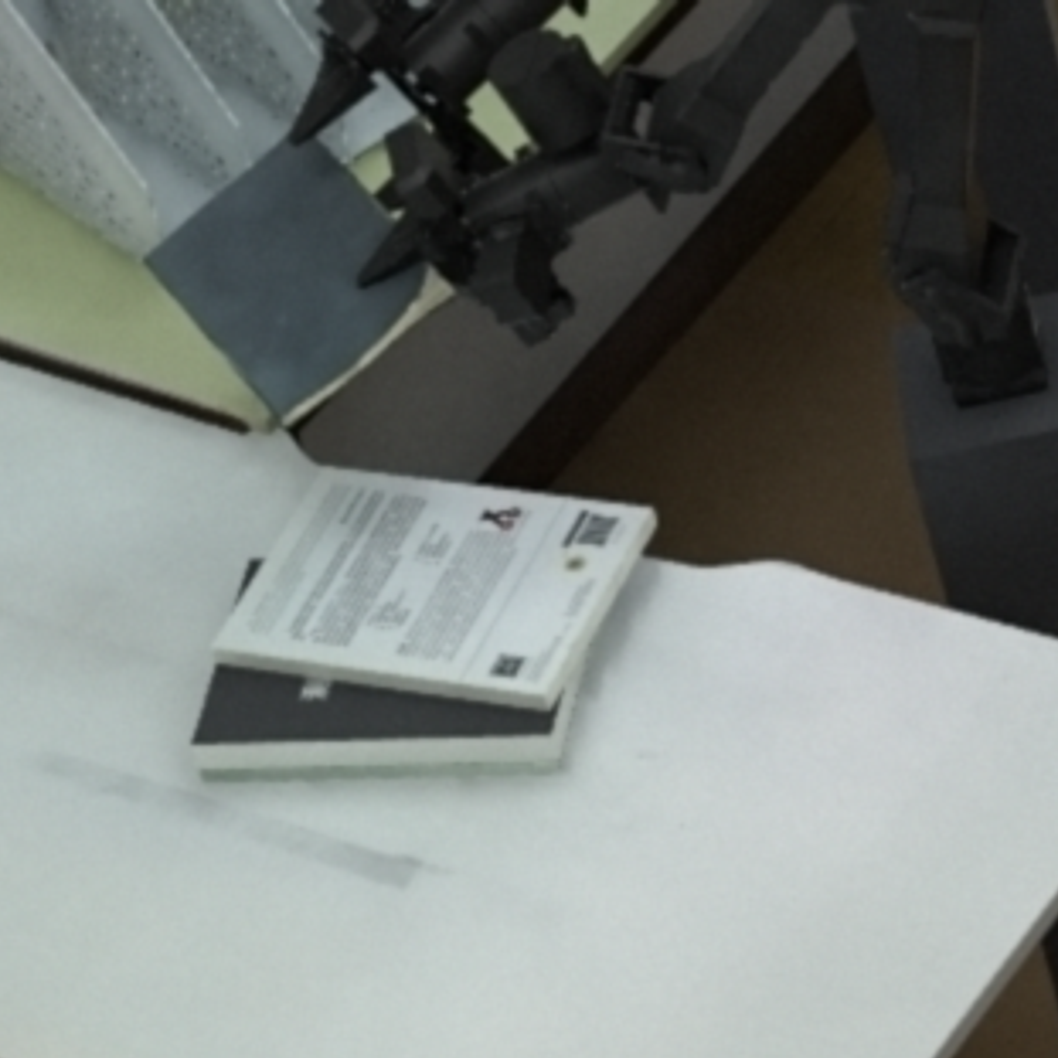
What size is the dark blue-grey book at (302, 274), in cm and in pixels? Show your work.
Actual span ≈ 15.0 cm
Opposite edges: (214, 349), (383, 206)
Span in pixels = sqrt((383 - 214)^2 + (349 - 206)^2) = 221 px
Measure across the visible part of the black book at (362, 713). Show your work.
Actual span ≈ 26.1 cm
Opposite edges: (197, 724), (574, 700)
Span in pixels = sqrt((574 - 197)^2 + (724 - 700)^2) = 378 px
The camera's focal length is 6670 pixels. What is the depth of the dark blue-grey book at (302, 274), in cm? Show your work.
Depth = focal length * actual span / span in pixels = 6670 * 15.0 / 221 = 452.7 cm
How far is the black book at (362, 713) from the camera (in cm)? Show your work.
Depth = focal length * actual span / span in pixels = 6670 * 26.1 / 378 = 460.5 cm
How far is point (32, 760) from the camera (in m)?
4.589
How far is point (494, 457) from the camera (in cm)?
572.3
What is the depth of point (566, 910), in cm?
435.2
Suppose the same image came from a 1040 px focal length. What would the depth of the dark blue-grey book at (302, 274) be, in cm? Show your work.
Depth = focal length * actual span / span in pixels = 1040 * 15.0 / 221 = 70.6 cm
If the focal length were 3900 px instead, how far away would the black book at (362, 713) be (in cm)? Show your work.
Depth = focal length * actual span / span in pixels = 3900 * 26.1 / 378 = 269.3 cm
